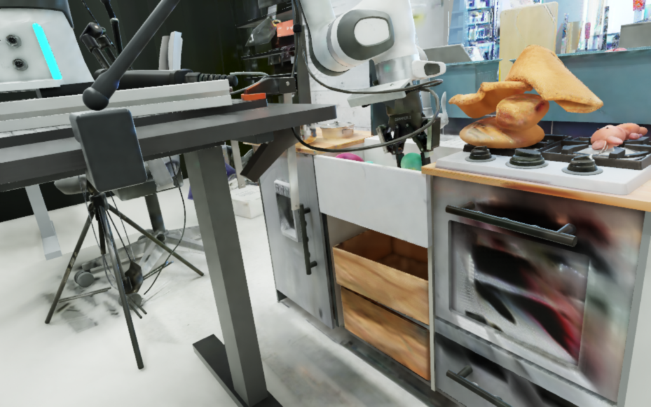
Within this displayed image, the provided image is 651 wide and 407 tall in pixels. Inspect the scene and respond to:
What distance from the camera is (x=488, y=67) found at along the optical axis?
0.901 m

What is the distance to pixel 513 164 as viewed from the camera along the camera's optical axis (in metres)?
0.640

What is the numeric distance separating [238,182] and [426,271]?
21.46 inches

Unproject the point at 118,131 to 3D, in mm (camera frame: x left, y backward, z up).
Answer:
(205, -410, 71)

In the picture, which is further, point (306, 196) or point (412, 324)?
point (306, 196)

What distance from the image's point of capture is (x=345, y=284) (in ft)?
3.510

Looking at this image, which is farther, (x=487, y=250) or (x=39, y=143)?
(x=487, y=250)

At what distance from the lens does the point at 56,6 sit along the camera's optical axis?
59.2cm

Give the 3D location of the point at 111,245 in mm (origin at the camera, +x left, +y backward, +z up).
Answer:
(666, -1288, -132)

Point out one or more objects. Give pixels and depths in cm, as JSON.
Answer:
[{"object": "orange towel", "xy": [552, 84], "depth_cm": 60.1}, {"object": "tripod stand", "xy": [130, 282], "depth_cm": 142.8}]

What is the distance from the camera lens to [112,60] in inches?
38.98

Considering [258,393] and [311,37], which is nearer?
[311,37]

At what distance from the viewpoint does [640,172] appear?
552 millimetres

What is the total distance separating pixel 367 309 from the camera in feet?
3.435

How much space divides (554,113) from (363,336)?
69.5 centimetres

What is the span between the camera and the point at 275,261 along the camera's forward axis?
54.35 inches

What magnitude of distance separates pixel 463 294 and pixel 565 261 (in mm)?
216

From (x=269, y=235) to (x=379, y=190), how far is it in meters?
0.594
